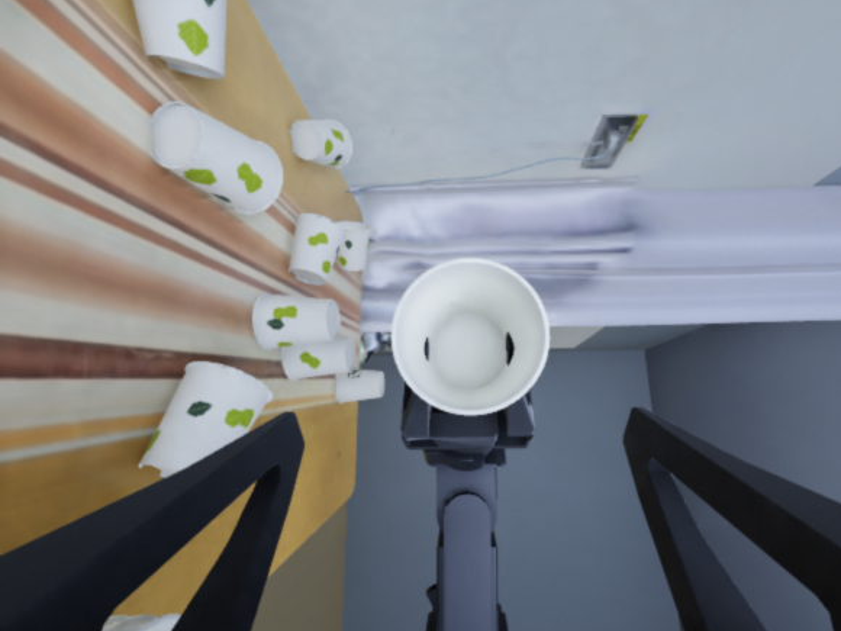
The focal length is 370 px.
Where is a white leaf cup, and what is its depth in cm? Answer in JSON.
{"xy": [253, 192], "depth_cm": 34.6}
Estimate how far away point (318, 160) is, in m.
0.560
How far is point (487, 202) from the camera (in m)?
0.965
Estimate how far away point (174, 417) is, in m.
0.283
